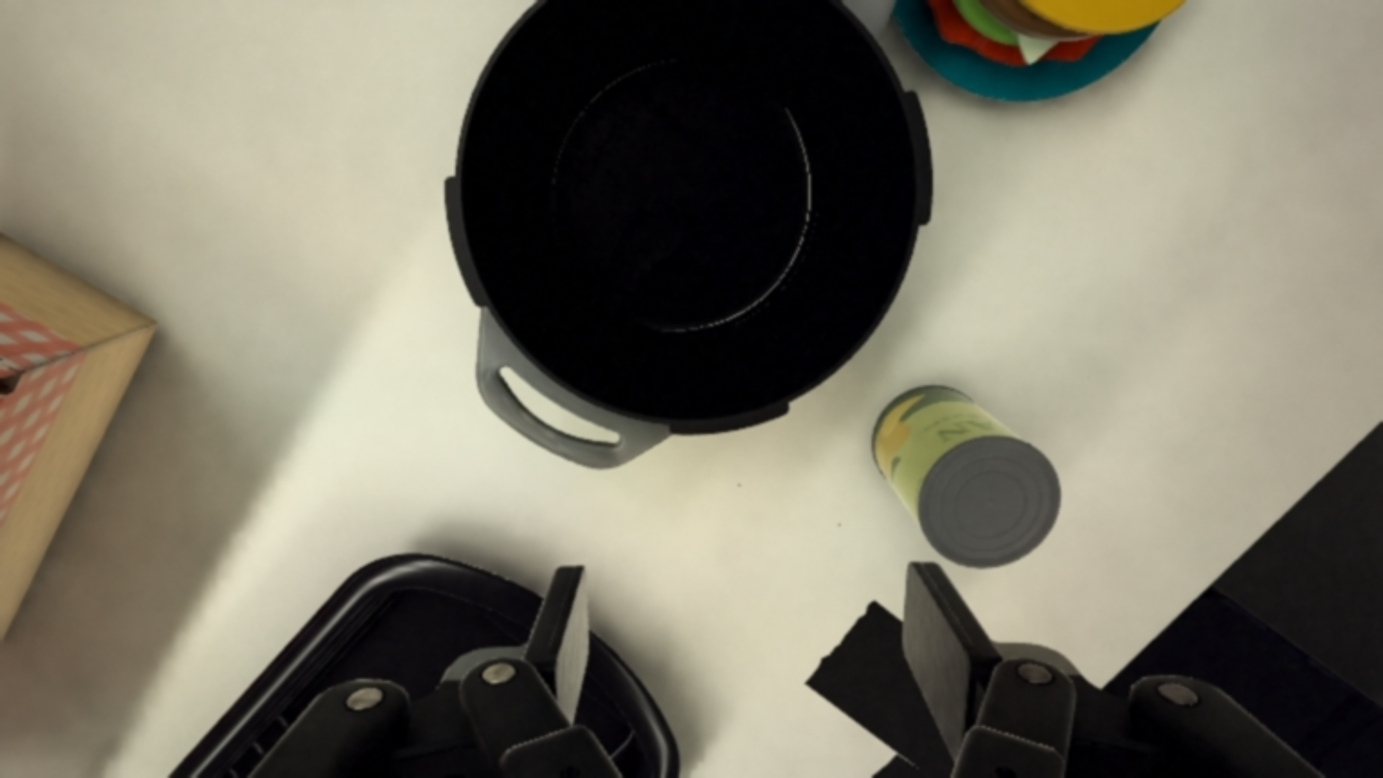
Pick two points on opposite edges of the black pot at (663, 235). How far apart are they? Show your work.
True size ≈ 11.6 cm
Edge pixels: (450, 235), (916, 235)
Apparent size = 916 − 450 = 466 px
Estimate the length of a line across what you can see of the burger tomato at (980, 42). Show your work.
True size ≈ 3.3 cm
Edge pixels: (931, 8), (1014, 66)
Apparent size = √((1014 − 931)² + (66 − 8)²) = 101 px
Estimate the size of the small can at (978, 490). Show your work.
True size ≈ 7.3 cm
Edge pixels: (889, 401), (1035, 547)
Apparent size = √((1035 − 889)² + (547 − 401)²) = 206 px
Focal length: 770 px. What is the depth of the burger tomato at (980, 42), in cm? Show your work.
Distance = focal length × true size / apparent size = 770 × 3.3 / 101 = 25.2 cm
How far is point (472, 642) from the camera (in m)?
0.314
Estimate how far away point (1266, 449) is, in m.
0.301
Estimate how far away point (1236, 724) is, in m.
0.106
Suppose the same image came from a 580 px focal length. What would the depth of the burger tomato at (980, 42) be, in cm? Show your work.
Distance = focal length × true size / apparent size = 580 × 3.3 / 101 = 19.0 cm
